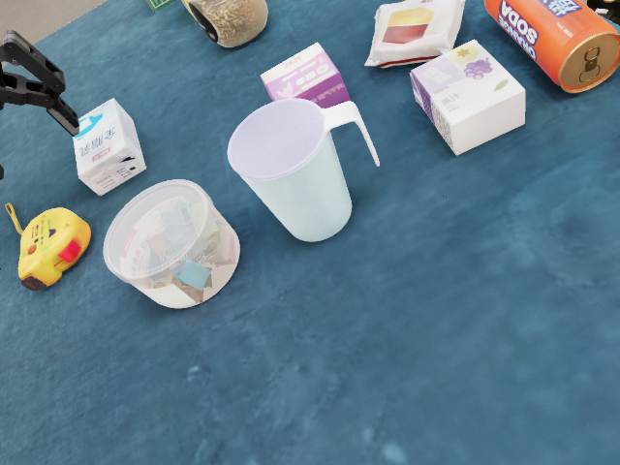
What's the depth to the white milk carton at column 105, row 144? Tell me briefly.
=> The white milk carton at column 105, row 144 sits about 566 millimetres away.
Out of the light blue pitcher at column 306, row 191 and the surface at column 293, row 77, which is closer in? Tell me briefly.
=> The light blue pitcher at column 306, row 191 sits closer.
distance camera the surface at column 562, row 41
Tell me briefly.
=> It's 399 millimetres away.
Seen from the camera, which is farther off, the tape measure at column 49, row 231 or the surface at column 311, row 218? Tell me briefly.
=> The tape measure at column 49, row 231 is more distant.
Quick one: depth of the surface at column 377, row 22? Tell me briefly.
=> About 545 millimetres.
The white milk carton at column 105, row 144 from the light blue pitcher at column 306, row 191, distance? Tell me briefly.
=> Looks like 309 millimetres.
please estimate depth for the surface at column 417, row 96
Tell me briefly.
=> Somewhere near 473 millimetres.
Which is nearer to the camera, would you say: the surface at column 292, row 216 or the surface at column 46, row 270? Tell me briefly.
=> The surface at column 292, row 216 is closest.
